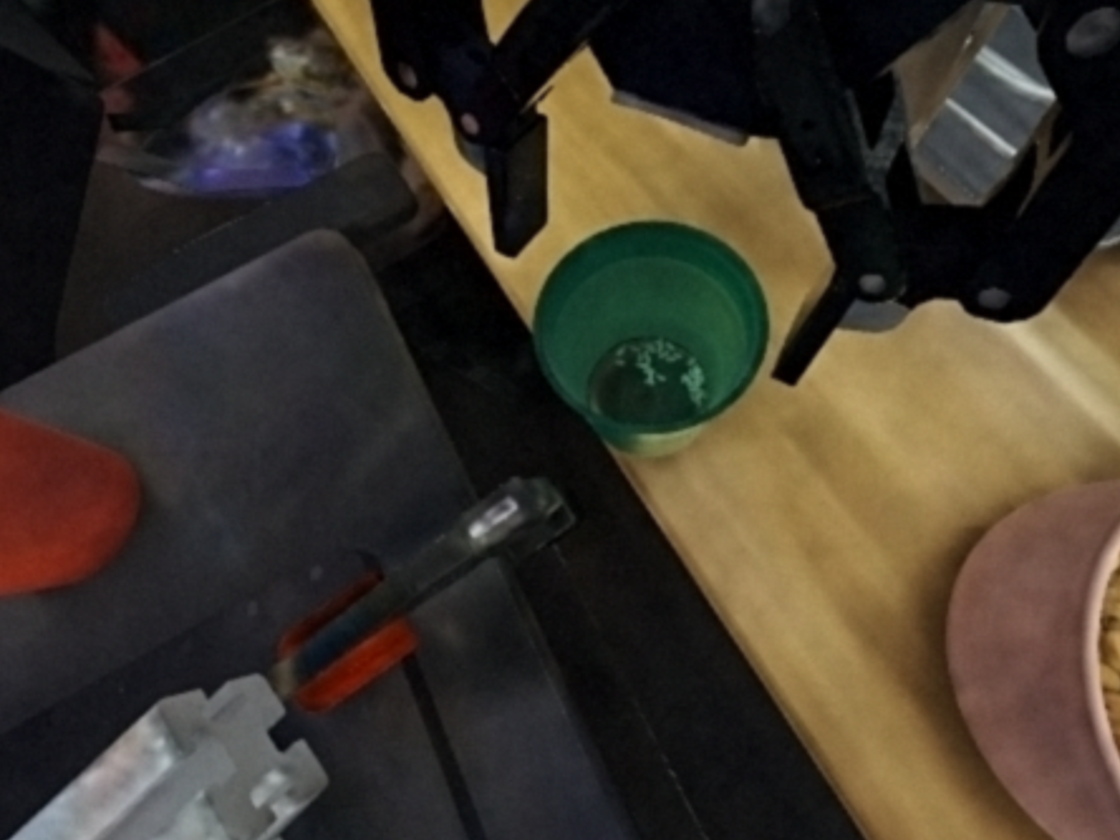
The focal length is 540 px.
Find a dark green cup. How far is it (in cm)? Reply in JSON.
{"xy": [624, 321], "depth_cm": 24.0}
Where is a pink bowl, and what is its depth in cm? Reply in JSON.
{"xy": [1025, 634], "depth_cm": 15.4}
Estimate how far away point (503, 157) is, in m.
0.140
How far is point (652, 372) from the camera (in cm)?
25.2
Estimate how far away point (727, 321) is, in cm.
20.2
